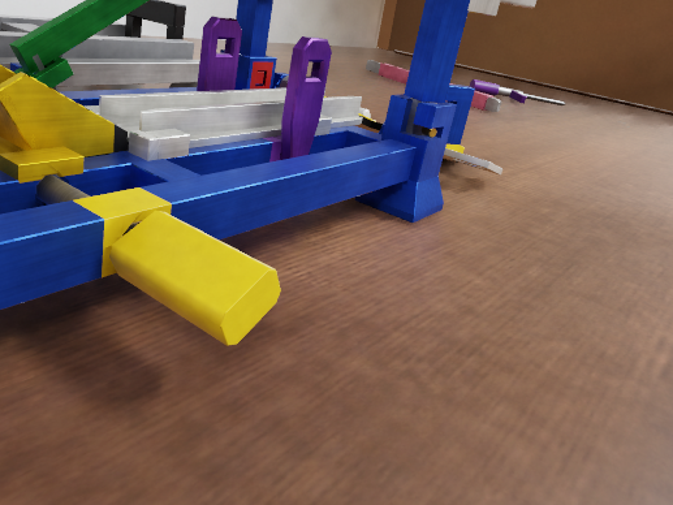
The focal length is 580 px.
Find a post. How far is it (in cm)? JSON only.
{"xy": [439, 40], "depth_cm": 22.0}
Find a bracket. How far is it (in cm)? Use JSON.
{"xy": [307, 117], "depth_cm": 21.6}
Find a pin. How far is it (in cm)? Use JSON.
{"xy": [224, 275], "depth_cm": 11.2}
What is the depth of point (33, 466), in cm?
9.7
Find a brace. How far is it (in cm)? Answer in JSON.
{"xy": [55, 46], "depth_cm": 19.6}
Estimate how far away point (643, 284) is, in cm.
21.4
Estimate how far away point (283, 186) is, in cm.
16.7
